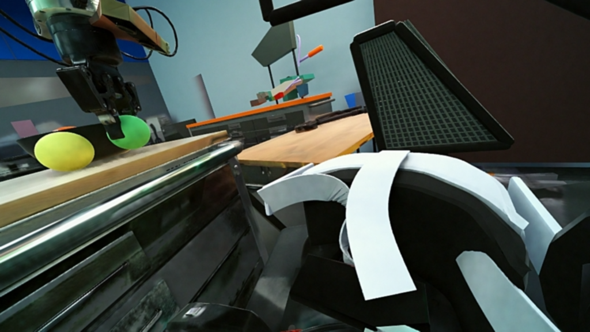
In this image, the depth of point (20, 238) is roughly 5.3 inches.
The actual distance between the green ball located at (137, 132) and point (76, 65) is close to 4.5 inches.
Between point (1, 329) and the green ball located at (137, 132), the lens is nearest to point (1, 329).
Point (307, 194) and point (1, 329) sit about 9.8 inches from each other.
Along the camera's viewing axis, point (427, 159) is 7.2 inches out.
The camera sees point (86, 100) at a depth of 11.2 inches.
